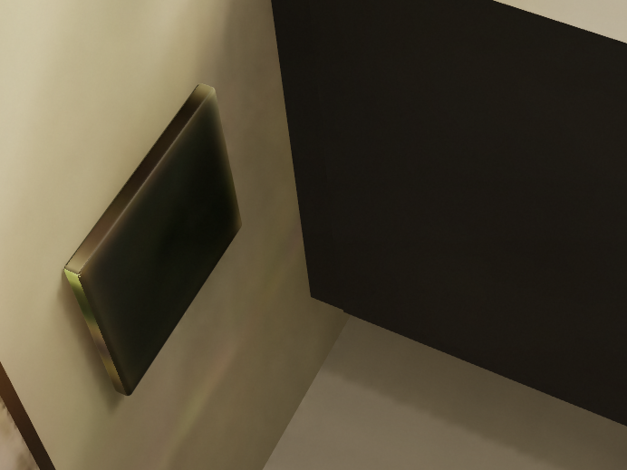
I'd like the distance from the camera to the black wall socket at (x=124, y=304). (in centimeters) Format: JSON
=> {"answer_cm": 50.7}
What's farther from the viewpoint: the spot at (x=30, y=336) or the spot at (x=209, y=285)? Format: JSON
=> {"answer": "spot at (x=209, y=285)"}
Using depth, how far is the black wall socket at (x=124, y=304) from the spot at (x=30, y=336)? (in centimeters) Format: JSON
=> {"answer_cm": 4.9}
How far does the camera sit from the spot at (x=230, y=140)? (in centimeters) Format: JSON
=> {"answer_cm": 56.3}
distance the spot at (x=264, y=214) and the spot at (x=107, y=181)
(in centimeters) Format: JSON
=> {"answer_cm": 15.9}
